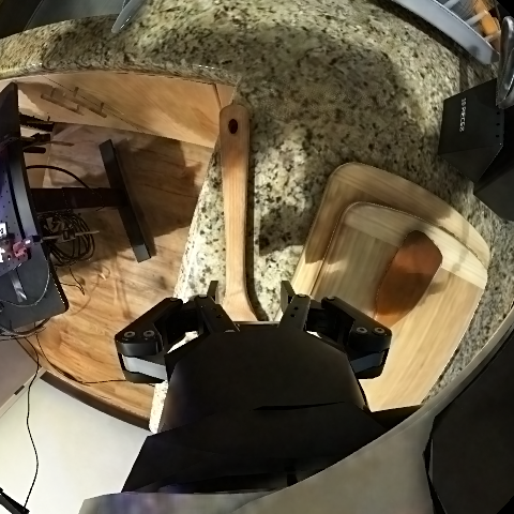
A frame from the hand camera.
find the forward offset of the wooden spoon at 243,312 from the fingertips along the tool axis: 6.1 centimetres
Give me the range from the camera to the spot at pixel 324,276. 25.1 centimetres
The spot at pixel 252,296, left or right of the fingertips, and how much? right by 0.6 centimetres
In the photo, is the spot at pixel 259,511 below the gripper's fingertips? yes
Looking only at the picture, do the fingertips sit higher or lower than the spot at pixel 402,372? higher
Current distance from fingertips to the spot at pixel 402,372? 27.3 centimetres
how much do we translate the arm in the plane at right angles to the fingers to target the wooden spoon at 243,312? left by 0.4 centimetres and down by 4.9 centimetres
